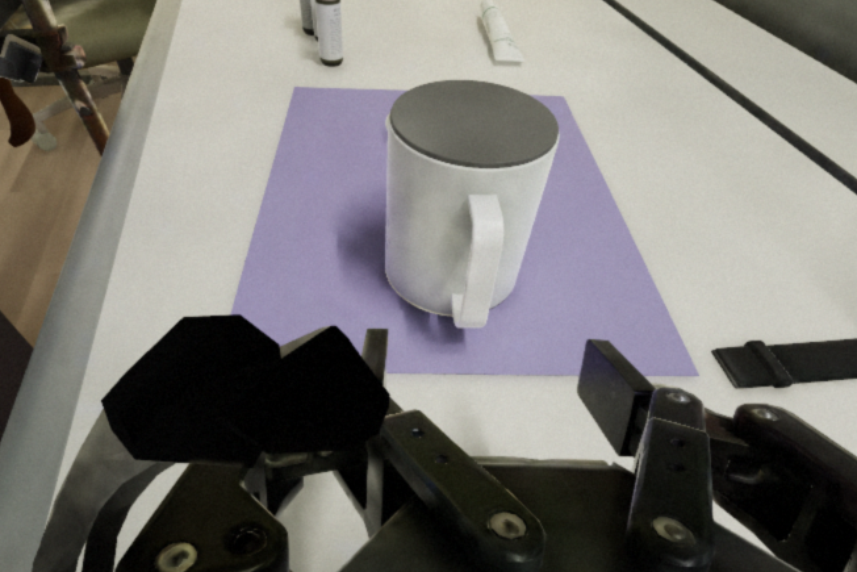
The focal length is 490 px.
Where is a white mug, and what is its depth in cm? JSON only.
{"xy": [481, 222], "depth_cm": 21.2}
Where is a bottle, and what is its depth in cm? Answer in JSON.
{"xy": [330, 33], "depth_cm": 47.6}
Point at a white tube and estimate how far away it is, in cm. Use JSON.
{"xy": [502, 34], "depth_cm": 54.0}
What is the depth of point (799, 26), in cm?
62.3
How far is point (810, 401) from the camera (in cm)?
26.4
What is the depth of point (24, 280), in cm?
126.0
